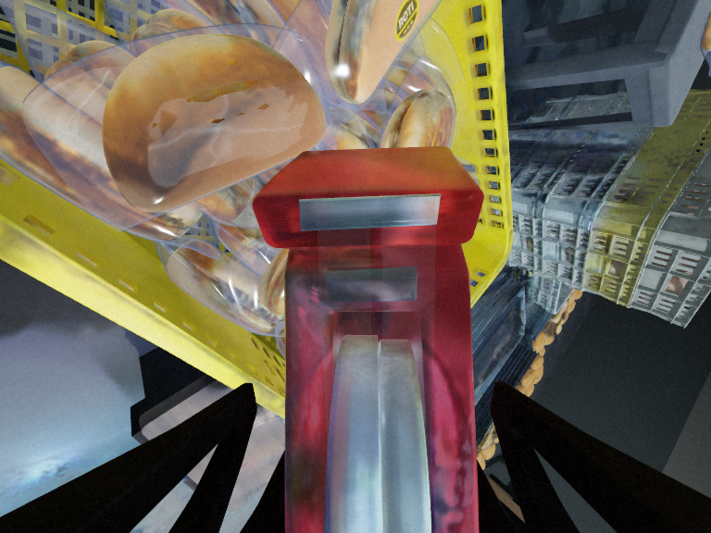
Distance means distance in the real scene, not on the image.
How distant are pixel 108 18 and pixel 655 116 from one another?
1037 millimetres

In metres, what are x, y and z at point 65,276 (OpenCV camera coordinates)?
(-0.151, 0.005, 0.151)

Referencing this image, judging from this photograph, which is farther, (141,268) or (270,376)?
(270,376)

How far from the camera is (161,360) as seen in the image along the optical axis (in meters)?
0.554

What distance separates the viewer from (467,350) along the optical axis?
100mm

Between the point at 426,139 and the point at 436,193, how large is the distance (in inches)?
10.21

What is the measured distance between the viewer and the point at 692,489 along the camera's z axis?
0.169 feet

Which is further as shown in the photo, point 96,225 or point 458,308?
point 96,225

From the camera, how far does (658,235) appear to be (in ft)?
2.386

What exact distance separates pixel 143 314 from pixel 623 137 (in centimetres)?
130.8

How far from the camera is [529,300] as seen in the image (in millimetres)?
1498

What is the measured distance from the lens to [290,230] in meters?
0.071

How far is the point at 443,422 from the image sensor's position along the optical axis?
0.329ft

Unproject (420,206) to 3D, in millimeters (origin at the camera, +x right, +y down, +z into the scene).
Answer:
(14, -13, 61)

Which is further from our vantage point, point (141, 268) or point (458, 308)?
point (141, 268)

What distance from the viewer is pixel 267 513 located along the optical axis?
0.110 metres

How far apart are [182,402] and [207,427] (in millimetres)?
434
